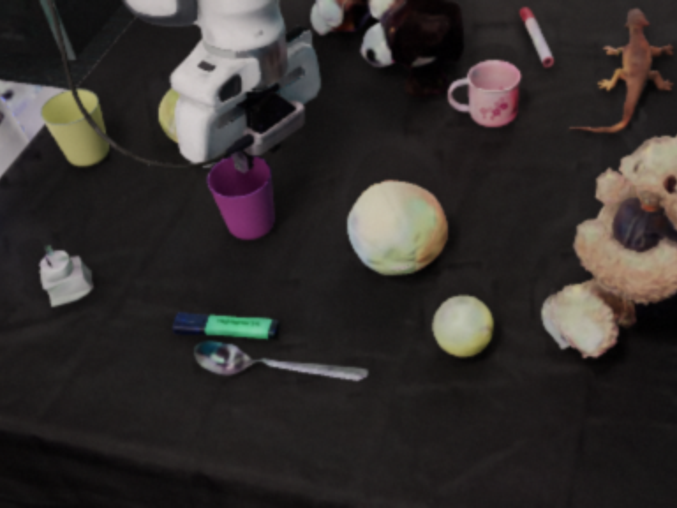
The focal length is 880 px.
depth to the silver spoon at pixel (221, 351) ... 96.8 cm
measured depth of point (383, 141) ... 119.4 cm
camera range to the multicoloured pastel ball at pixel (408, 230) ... 95.5 cm
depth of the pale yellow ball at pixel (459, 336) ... 89.6 cm
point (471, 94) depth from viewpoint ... 116.8 cm
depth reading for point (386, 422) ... 89.4 cm
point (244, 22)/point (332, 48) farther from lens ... point (332, 48)
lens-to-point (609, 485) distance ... 81.8 cm
